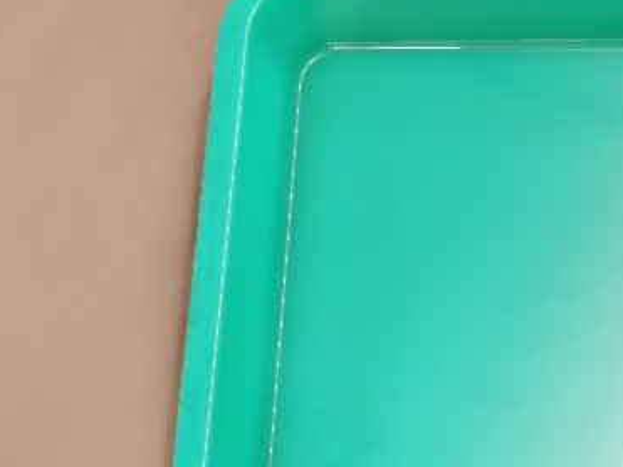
[request] Tell me the distance from the viewpoint to the spot at (400, 425). Tell me briefly.
[reply] That's 281 millimetres.
[request] How far off is the spot at (444, 225) from whoever took this picture? Tell me briefly.
[reply] It's roughly 299 millimetres from the lens.
[request] Determine whether the spot at (298, 178) is positioned at a distance of less than 200 millimetres from the camera. Reply YES or NO.
[reply] NO.
[request] Give me the range from the camera to the spot at (366, 378). Tell me briefly.
[reply] It's about 286 millimetres away.
[request] distance from the spot at (298, 178) to the spot at (111, 311)? Tell me briefly.
[reply] Around 69 millimetres.
[request] Tell me the distance between the spot at (382, 451) and the spot at (444, 225). Tell me briefly.
[reply] Estimated: 67 millimetres.
[request] depth of the spot at (382, 451)
Tell me briefly.
[reply] Looks like 279 millimetres.
[request] how far away is the spot at (111, 311) from the camera in this shot
Tell me briefly.
[reply] It's 304 millimetres away.
